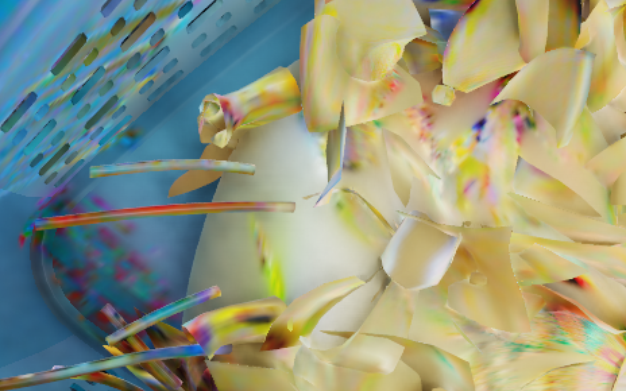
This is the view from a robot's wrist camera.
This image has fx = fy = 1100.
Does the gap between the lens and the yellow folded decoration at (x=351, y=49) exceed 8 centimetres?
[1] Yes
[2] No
[1]
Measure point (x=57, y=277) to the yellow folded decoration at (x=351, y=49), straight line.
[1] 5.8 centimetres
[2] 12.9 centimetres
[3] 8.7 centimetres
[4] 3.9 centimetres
[3]
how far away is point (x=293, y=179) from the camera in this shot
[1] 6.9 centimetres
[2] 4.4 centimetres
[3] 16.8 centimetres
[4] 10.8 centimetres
[3]
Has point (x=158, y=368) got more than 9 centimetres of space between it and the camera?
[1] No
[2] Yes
[2]
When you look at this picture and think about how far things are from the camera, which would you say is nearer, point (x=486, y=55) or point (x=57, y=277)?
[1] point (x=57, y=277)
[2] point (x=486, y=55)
[2]
